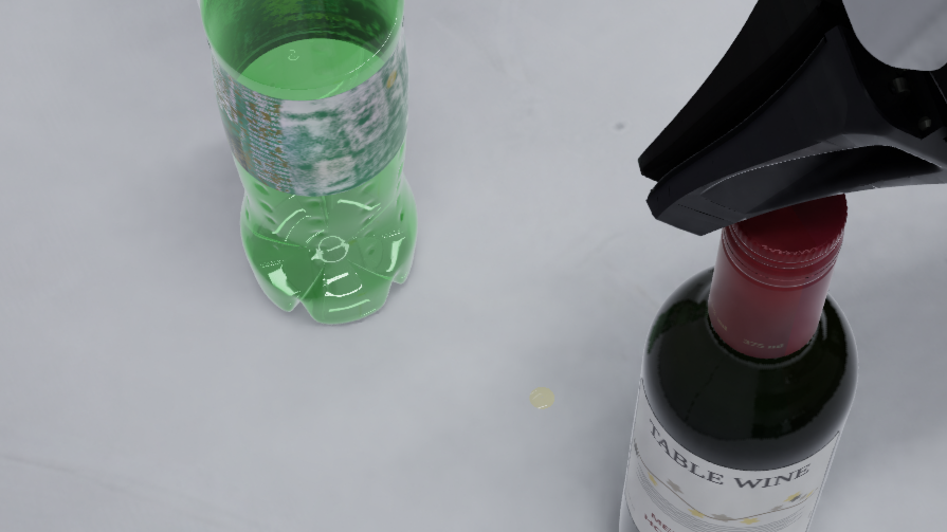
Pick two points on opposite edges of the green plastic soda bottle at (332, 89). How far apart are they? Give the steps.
True size ≈ 6.0 cm
Endpoints: (217, 103), (409, 80)
Apparent size = √((409 - 217)² + (103 - 80)²) = 193 px
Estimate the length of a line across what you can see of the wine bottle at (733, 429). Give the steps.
True size ≈ 5.9 cm
Endpoints: (635, 411), (835, 449)
Apparent size = √((835 - 635)² + (449 - 411)²) = 204 px
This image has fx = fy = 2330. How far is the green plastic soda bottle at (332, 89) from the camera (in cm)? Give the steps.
Depth = focal length · true size / apparent size = 2330 · 6.0 / 193 = 72.4 cm
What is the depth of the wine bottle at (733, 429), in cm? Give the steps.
Depth = focal length · true size / apparent size = 2330 · 5.9 / 204 = 67.4 cm
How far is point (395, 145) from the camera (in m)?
0.75
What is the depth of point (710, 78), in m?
0.55
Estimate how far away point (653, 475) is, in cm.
69.2
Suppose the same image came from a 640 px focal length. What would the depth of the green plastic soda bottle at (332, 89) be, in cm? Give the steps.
Depth = focal length · true size / apparent size = 640 · 6.0 / 193 = 19.9 cm
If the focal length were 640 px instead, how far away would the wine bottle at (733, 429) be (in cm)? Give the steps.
Depth = focal length · true size / apparent size = 640 · 5.9 / 204 = 18.5 cm
